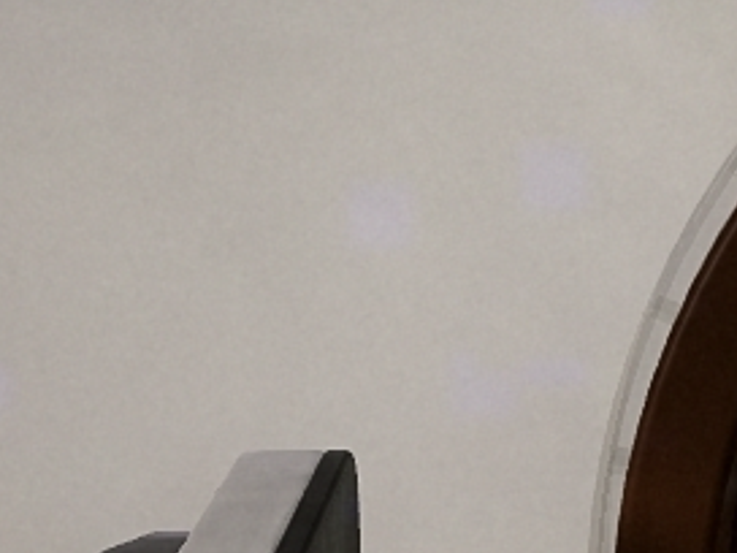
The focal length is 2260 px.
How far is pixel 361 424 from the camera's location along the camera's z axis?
0.28 metres

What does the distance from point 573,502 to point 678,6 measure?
62 mm

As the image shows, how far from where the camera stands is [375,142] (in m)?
0.28

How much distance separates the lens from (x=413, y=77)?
0.27 meters

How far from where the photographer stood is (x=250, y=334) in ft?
0.93

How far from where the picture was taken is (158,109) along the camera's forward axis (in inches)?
11.07

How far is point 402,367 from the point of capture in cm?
28.0

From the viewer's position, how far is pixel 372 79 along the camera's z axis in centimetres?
27.5

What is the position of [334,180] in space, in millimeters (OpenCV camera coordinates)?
(-4, -12, 278)

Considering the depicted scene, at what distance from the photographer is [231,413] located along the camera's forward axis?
28.6 cm

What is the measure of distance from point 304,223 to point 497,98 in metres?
0.03

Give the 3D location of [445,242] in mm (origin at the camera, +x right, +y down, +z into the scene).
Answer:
(9, -4, 276)

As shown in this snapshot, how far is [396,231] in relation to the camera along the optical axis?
0.910 feet

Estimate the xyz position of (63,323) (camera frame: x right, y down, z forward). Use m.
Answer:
(-0.038, 0.006, 0.288)
